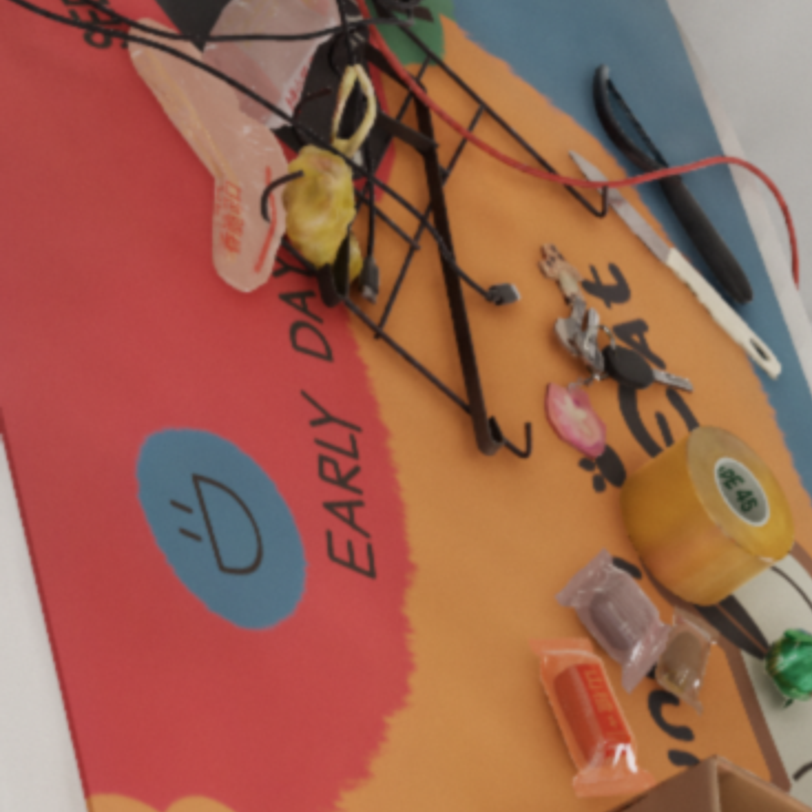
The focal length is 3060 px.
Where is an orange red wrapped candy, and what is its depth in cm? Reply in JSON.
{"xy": [560, 662], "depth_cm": 135.5}
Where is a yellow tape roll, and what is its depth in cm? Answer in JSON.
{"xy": [742, 523], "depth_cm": 147.7}
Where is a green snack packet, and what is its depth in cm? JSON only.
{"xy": [786, 662], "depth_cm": 149.2}
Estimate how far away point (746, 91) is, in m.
2.094
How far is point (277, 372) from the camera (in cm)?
133.3
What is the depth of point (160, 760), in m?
1.153
